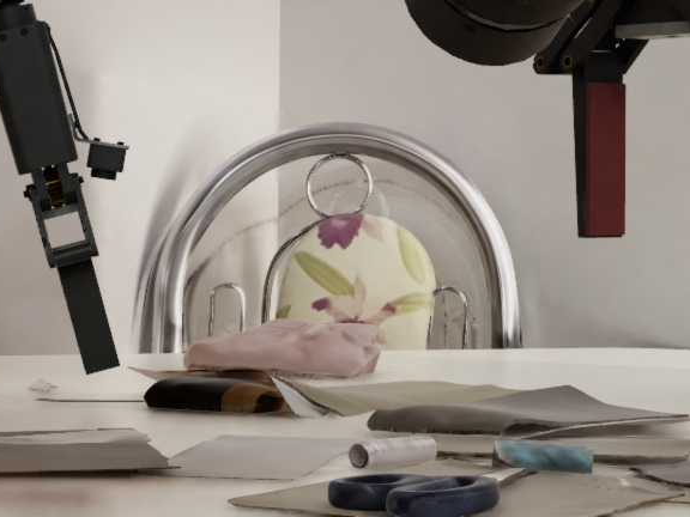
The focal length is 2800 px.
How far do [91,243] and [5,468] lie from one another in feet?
1.282

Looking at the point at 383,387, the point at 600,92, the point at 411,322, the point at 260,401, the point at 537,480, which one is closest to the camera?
the point at 600,92

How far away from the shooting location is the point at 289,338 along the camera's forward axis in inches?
85.14

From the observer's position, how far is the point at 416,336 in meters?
2.550

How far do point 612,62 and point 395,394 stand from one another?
0.694m

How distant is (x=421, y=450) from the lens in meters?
1.521

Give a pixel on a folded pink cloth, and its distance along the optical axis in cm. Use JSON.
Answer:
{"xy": [289, 352], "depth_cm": 213.3}

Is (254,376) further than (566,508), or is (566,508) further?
(254,376)

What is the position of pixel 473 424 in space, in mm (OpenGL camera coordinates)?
(76, -97, -1643)

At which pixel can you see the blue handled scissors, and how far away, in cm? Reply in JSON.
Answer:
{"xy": [358, 490], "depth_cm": 129.8}

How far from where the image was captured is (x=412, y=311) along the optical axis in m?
2.552

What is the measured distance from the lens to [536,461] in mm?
1478

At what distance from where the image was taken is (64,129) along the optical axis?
182.3 cm

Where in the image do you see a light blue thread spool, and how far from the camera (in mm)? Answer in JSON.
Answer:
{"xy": [513, 456], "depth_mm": 1479}

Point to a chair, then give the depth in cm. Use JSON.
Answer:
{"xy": [352, 263], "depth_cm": 255.9}

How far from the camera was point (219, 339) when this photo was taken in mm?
2169

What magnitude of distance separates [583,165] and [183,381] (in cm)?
63.1

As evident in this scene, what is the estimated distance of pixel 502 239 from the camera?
2565 mm

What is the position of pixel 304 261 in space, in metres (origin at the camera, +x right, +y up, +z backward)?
(-0.037, -0.003, -2.560)

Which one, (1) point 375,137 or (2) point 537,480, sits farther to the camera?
(1) point 375,137

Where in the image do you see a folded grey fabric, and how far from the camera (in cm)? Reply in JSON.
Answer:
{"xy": [544, 406], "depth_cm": 177.9}

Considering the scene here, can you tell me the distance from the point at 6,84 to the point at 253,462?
0.413 meters

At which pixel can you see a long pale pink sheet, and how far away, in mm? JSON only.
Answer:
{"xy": [282, 462], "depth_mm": 1515}
